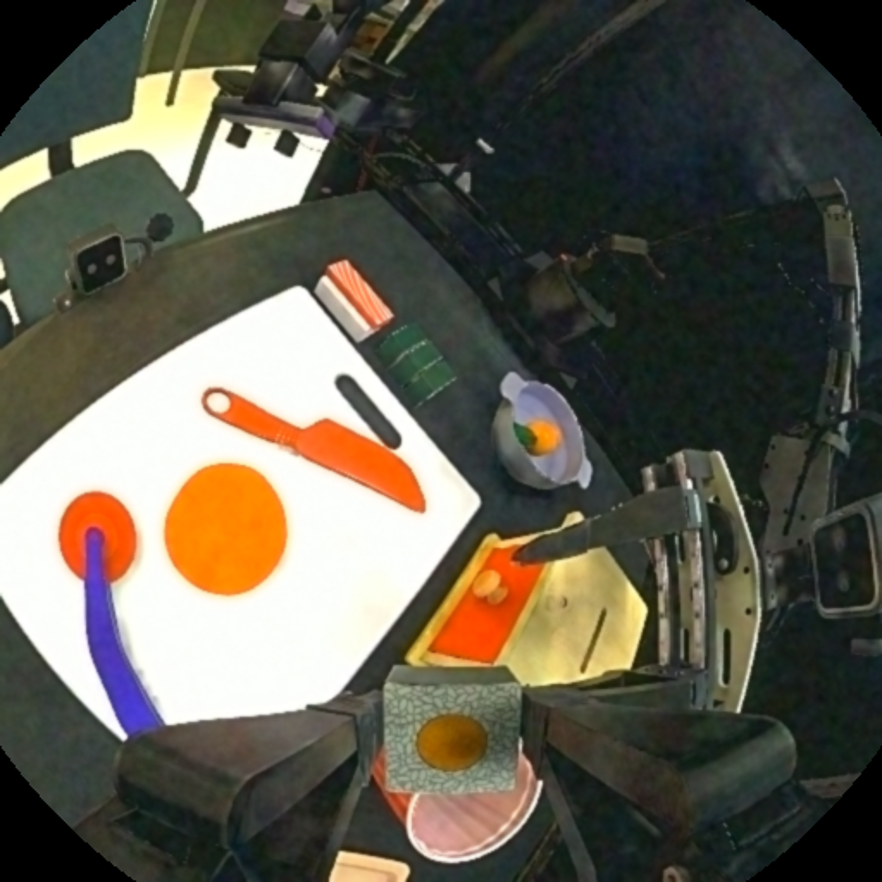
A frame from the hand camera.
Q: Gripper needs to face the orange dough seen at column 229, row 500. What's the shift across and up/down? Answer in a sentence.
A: To face the orange dough head-on, the hand should translate 14.4 centimetres to the left and 5.1 centimetres up.
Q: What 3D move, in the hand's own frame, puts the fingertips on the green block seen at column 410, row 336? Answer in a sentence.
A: In the tool frame, the offset from the fingertips to the green block seen at column 410, row 336 is 3.1 centimetres to the left, 19.9 centimetres up and 21.8 centimetres forward.
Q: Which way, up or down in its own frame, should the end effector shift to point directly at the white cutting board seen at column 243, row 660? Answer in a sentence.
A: In the gripper frame, pointing straight at the white cutting board seen at column 243, row 660 requires the gripper to move down.
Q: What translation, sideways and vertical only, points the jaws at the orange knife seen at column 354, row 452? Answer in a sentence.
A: Getting the TCP in line with the orange knife takes 7.3 centimetres to the left and 9.0 centimetres up.
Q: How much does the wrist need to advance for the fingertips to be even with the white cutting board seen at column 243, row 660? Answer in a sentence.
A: Projected onto the approach axis, the distance from the fingertips to the white cutting board comes to 10.7 centimetres.
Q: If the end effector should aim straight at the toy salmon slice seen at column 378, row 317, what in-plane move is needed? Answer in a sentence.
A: To point right at the toy salmon slice seen at column 378, row 317, I need to shift 6.0 centimetres to the left and 21.4 centimetres up.
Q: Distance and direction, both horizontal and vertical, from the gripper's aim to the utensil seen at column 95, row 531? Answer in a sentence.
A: The in-plane displacement between the gripper axis and the utensil seen at column 95, row 531 amounts to 21.4 centimetres to the left and 2.8 centimetres up.
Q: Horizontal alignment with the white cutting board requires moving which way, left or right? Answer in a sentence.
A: Compared with the jaws, the white cutting board is off to the left.
